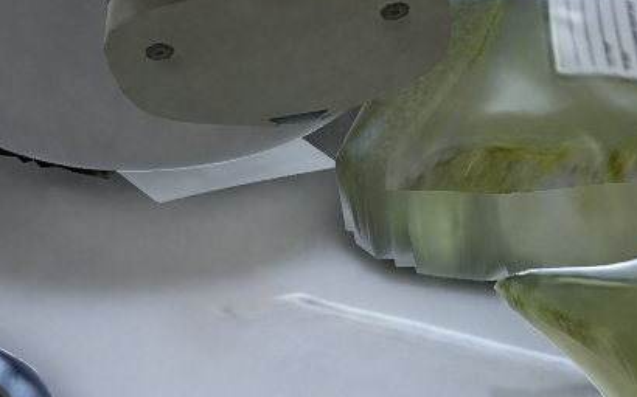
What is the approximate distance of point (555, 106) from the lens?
0.37 meters

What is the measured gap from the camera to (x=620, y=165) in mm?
360

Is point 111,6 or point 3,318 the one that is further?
point 3,318

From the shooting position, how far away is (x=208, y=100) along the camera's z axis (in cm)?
21.1

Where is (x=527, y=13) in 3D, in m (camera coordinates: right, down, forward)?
(0.069, -0.062, 0.387)

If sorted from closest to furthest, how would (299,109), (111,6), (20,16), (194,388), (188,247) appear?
(111,6), (299,109), (194,388), (20,16), (188,247)

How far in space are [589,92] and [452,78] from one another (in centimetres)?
4.4

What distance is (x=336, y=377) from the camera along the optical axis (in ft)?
1.15

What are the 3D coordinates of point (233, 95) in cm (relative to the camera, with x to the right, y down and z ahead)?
(-1.5, -1.9, 21.1)

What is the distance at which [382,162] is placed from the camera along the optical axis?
0.38 m

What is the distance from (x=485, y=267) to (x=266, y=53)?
0.663 feet

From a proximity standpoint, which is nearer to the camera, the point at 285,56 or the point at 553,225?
the point at 285,56

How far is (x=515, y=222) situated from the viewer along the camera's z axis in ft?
1.22

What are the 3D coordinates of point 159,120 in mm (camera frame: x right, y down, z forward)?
(-54, -27, 392)

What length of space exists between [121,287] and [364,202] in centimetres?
8.5

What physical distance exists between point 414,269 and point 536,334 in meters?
0.05

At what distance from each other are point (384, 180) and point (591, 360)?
101 millimetres

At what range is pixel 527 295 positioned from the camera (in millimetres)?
316

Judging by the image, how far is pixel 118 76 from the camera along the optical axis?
200 millimetres

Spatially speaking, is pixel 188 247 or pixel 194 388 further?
pixel 188 247

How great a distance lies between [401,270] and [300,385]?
0.07 m

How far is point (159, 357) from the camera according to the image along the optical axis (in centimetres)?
35.3

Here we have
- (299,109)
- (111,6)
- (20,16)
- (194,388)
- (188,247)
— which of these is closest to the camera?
(111,6)
